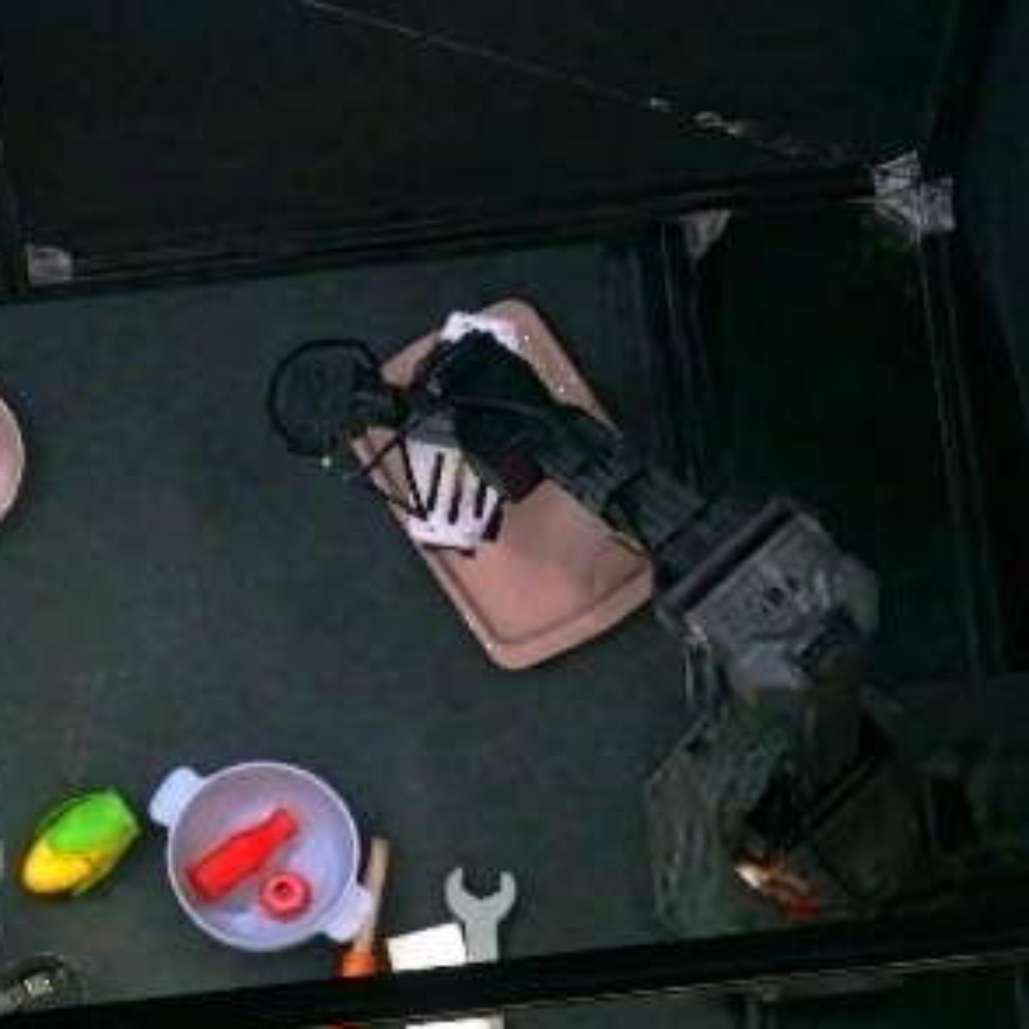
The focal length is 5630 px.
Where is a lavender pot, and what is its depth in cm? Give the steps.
Pixel: (267, 785)
Opposite edges: (168, 868), (357, 840)
Size in pixels = √((357 - 168)² + (868 - 840)²) = 191 px
True size ≈ 12.1 cm
Depth = focal length × true size / size in pixels = 5630 × 12.1 / 191 = 356.7 cm
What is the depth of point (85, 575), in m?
3.65
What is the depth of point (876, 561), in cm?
364.6
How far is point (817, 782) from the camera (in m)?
3.39
